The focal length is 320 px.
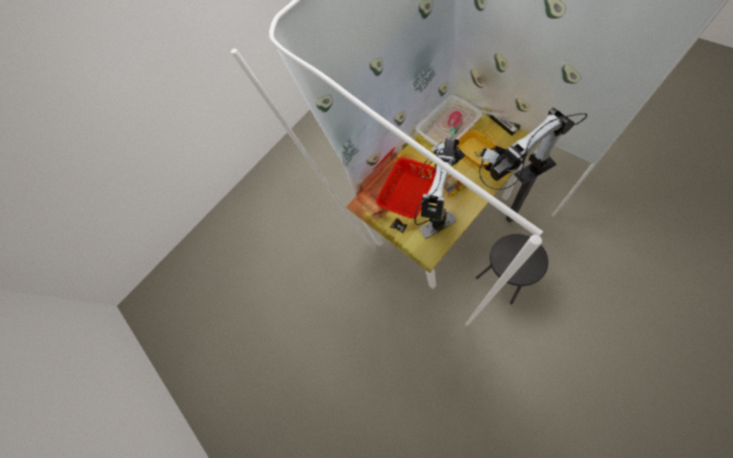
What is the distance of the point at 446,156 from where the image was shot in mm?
1416

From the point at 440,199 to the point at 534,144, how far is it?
18.91 inches

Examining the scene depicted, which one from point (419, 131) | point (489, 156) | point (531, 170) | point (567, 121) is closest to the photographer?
point (567, 121)

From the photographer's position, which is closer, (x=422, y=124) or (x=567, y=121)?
(x=567, y=121)

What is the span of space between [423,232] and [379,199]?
1.001ft

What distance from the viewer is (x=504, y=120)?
185.3cm

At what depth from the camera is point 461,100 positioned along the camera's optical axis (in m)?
1.891

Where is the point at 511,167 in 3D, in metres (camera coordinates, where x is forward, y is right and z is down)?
(1.438, 0.658, -0.280)

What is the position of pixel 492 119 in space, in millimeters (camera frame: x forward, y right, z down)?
(1912, 765, -661)

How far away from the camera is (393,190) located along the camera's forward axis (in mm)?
1874

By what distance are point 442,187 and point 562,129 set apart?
58.0 centimetres

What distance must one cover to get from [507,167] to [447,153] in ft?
0.895

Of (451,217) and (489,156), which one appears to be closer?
(489,156)

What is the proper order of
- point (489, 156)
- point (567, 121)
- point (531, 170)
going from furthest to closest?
point (531, 170), point (489, 156), point (567, 121)

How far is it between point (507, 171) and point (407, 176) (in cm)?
60.8

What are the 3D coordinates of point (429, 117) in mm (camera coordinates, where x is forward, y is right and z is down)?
(1909, 378, -672)

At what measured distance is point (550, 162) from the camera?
173.0 centimetres

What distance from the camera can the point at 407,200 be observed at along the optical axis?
1.851 metres

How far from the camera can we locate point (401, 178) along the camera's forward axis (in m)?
1.900

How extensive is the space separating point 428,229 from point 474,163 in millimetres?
475

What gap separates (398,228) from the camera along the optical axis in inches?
70.64

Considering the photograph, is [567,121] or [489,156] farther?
[489,156]

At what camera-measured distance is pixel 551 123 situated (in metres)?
1.338
